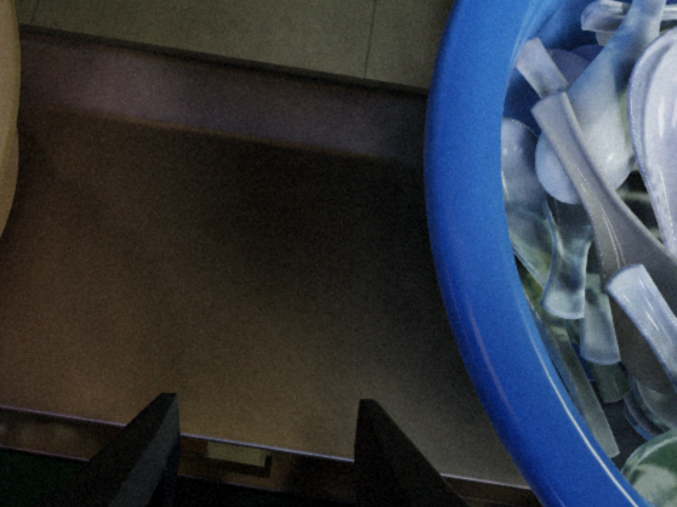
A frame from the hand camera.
- lateral move to align with the point at (205, 119): 4.1 centimetres to the left
- end effector lateral offset to the point at (55, 278): 11.1 centimetres to the left
- remaining stroke from the fingertips to the point at (205, 119): 21.8 centimetres
